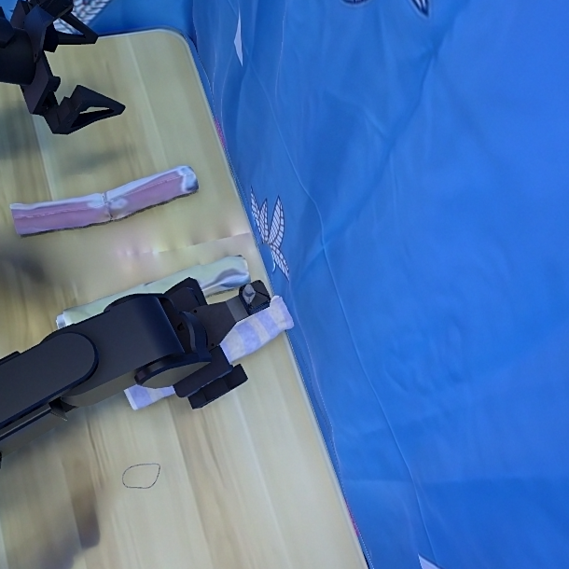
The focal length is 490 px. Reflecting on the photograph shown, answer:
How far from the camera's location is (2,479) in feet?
1.97

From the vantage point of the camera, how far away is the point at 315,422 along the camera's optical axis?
2.213 ft

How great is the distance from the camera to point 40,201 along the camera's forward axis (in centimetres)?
73.4

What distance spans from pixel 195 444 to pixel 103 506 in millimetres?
132

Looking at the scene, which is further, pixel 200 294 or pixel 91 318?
pixel 200 294

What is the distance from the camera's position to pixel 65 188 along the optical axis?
0.75 metres

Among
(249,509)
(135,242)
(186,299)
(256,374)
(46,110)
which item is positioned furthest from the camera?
(135,242)

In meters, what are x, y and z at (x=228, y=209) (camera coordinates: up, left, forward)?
(0.115, 0.086, 0.770)

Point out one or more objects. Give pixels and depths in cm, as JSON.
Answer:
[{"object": "pink rolled towel", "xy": [67, 213], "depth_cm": 70.0}]

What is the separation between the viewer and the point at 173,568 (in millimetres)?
590

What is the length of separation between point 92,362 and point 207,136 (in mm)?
518

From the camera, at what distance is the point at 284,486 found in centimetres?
64.0

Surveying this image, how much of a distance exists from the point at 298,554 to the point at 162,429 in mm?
238

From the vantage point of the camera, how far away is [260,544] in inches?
24.09

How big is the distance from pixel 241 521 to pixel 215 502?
0.134ft

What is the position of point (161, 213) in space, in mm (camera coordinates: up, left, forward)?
(106, 185, 753)

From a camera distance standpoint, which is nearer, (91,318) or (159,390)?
(91,318)

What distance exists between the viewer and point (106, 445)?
630 mm
